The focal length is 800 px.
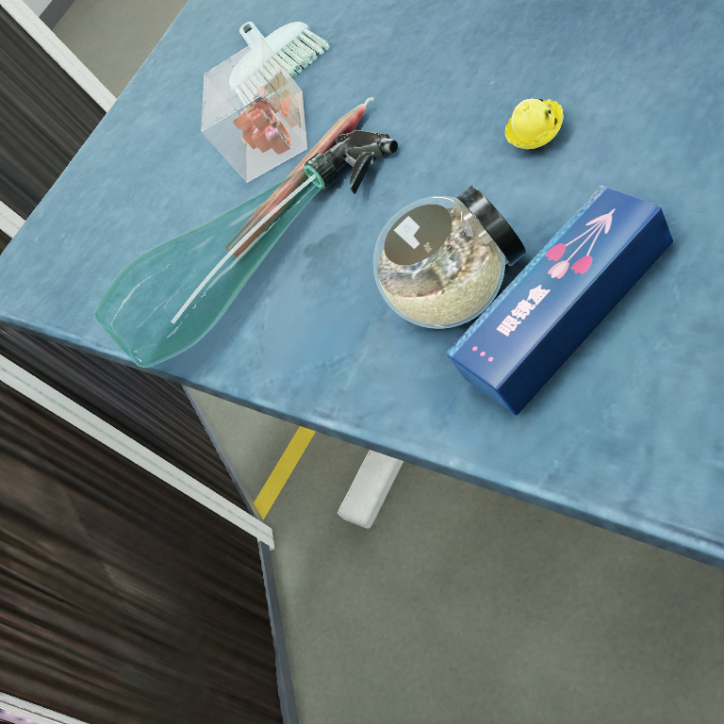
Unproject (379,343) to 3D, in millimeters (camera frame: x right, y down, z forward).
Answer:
(14, -15, 637)

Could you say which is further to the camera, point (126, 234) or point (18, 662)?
point (126, 234)

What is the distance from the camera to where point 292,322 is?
705 millimetres

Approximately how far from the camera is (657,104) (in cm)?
62.0

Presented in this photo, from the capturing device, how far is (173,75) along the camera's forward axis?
1.12 meters

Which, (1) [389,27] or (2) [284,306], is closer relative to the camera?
(2) [284,306]

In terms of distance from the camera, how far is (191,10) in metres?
1.21

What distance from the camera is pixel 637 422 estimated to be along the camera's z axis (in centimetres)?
48.9

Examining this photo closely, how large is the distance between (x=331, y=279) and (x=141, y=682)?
623 millimetres

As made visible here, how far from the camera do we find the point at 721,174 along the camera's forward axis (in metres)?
0.55

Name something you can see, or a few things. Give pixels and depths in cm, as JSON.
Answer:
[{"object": "green spray bottle", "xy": [210, 270], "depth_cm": 71.1}, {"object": "white hand brush", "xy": [280, 41], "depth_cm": 98.3}, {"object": "blue box", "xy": [540, 319], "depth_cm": 52.0}, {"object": "translucent box", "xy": [267, 114], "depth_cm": 80.6}]

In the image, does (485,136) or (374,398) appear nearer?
(374,398)

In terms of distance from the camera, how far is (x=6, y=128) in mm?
1666

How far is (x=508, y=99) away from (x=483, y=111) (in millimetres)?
25

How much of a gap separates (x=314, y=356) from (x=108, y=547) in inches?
23.09

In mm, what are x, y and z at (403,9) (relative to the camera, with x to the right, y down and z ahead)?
(47, -391, 892)

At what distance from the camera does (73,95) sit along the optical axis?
6.084 feet

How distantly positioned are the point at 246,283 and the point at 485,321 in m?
0.30
